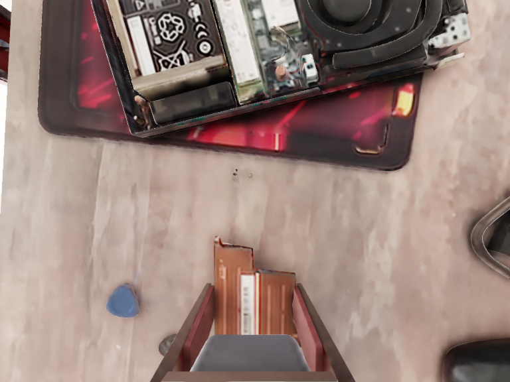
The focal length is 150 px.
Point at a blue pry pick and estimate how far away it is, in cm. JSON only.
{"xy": [124, 300], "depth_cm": 13.3}
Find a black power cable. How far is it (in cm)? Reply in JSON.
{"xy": [474, 238], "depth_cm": 12.8}
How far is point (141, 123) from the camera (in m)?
0.12
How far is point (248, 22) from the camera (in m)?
0.11
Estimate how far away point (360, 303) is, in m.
0.13
